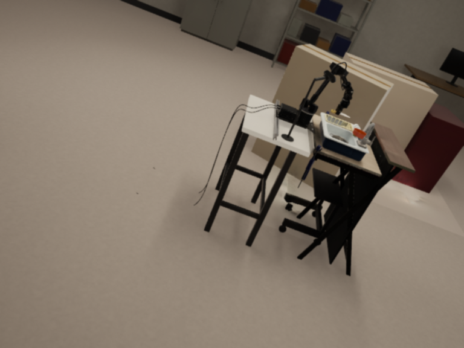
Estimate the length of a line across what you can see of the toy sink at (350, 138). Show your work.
Real size ≈ 30.2 cm
Opposite edges: (320, 132), (372, 143)
Size in pixels = √((372 - 320)² + (143 - 132)²) = 53 px
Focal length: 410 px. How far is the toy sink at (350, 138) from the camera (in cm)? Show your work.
Distance from the camera = focal length · real size / size in pixels = 410 · 30.2 / 53 = 233.6 cm
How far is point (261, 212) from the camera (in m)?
2.478
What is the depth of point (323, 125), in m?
2.409
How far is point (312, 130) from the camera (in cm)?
243.4
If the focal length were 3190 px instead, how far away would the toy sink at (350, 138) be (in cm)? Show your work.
Distance from the camera = focal length · real size / size in pixels = 3190 · 30.2 / 53 = 1817.7 cm
